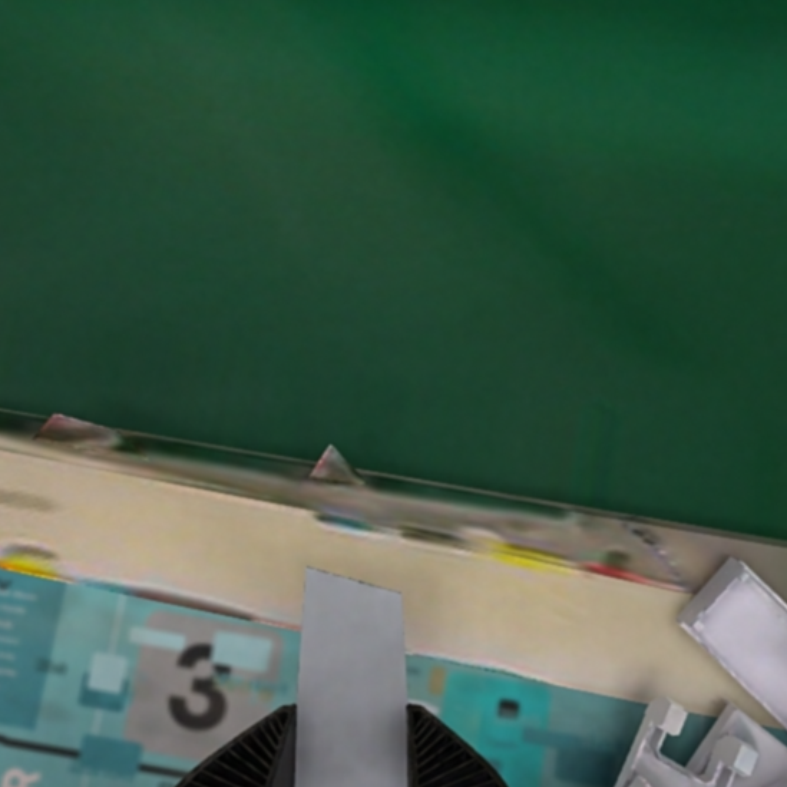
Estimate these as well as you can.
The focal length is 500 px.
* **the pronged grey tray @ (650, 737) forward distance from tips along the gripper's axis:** 5 centimetres
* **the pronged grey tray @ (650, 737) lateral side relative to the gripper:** right
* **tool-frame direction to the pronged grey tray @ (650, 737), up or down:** down
